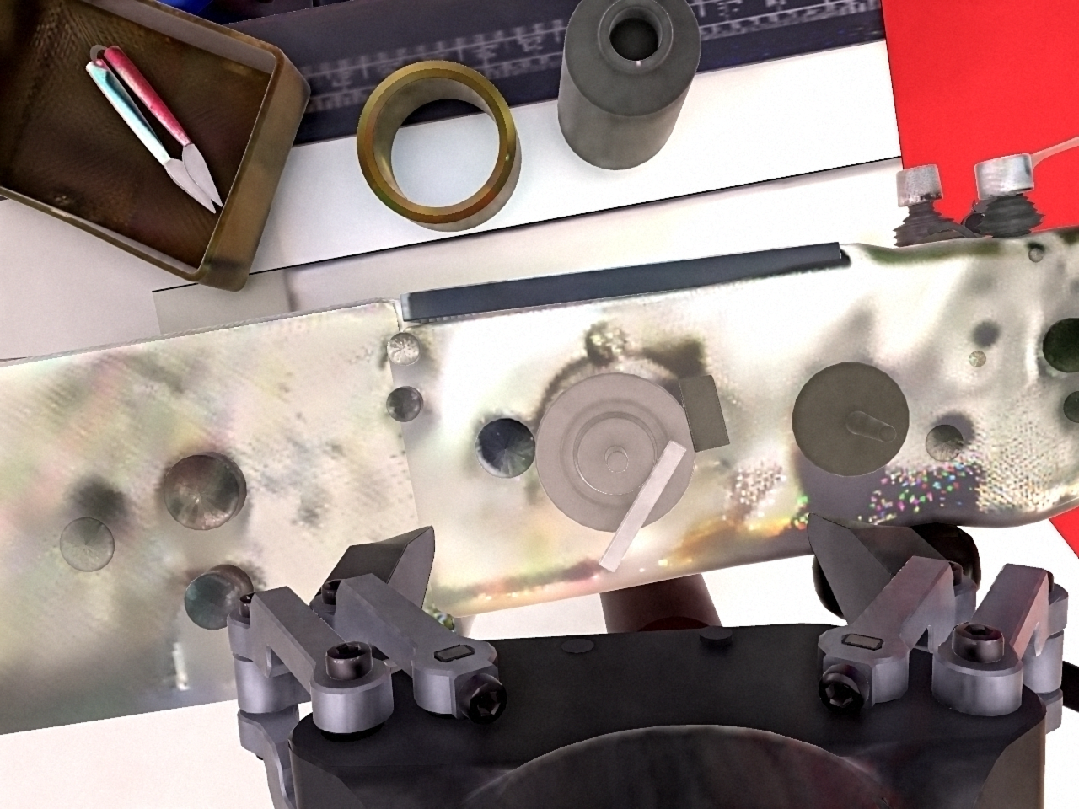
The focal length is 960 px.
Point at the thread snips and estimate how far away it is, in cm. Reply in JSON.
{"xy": [192, 170], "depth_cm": 50.5}
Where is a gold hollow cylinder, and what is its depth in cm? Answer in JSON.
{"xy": [499, 190], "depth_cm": 46.1}
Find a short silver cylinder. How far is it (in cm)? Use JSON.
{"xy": [1008, 169], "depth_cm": 28.5}
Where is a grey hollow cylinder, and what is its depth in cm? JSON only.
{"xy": [610, 94], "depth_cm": 37.3}
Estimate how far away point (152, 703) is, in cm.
30.5
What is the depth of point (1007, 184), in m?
0.28
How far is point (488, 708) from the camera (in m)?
0.12
